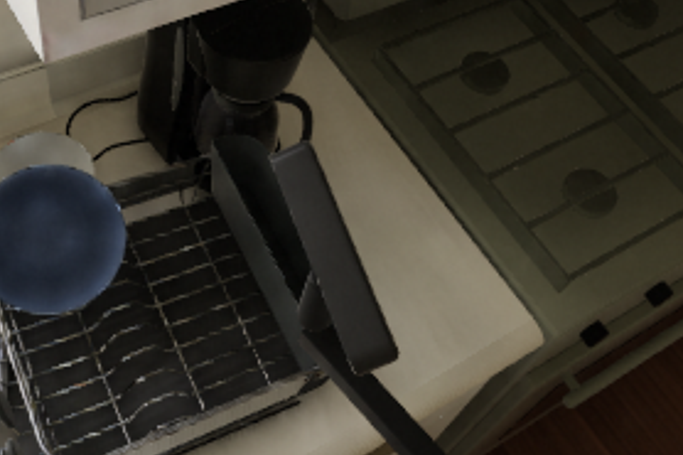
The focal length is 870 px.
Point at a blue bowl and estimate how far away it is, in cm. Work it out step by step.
Position in the image: (62, 215)
Opposite edges: (47, 164), (47, 314)
Span in the image = 314 - 164 = 150 px
True span ≈ 17.1 cm
Distance from the camera = focal length · true span / span in the image = 870 · 17.1 / 150 = 99.2 cm
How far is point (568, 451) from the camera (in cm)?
206.1
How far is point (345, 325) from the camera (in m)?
0.59
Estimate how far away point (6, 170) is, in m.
1.18
